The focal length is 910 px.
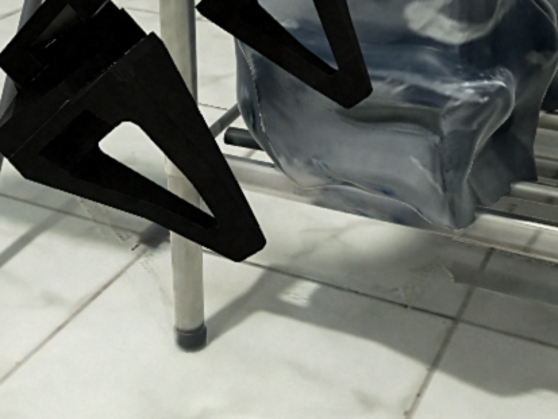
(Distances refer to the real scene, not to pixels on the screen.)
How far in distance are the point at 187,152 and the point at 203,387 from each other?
92.0cm

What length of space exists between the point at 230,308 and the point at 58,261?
0.29 m

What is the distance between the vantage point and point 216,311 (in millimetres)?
1282

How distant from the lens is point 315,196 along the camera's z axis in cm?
103.8

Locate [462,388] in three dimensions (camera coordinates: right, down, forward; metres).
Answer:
(0.226, 0.220, 1.152)

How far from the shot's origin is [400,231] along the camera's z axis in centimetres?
146.4

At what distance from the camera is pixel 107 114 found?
254 millimetres

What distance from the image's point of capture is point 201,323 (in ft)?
3.91

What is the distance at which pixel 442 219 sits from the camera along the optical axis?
93.7cm

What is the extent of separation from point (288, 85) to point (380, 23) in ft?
0.46

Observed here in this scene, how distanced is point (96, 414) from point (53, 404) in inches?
2.28

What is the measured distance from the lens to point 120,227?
57.90 inches

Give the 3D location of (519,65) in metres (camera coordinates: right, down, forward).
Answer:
(0.240, -0.144, 0.911)

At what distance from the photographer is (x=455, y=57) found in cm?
86.9

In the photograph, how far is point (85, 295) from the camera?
1.31 m

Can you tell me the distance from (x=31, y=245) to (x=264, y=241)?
1203 mm

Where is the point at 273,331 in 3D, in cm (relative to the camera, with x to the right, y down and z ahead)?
(-0.8, 16.5, 124.5)
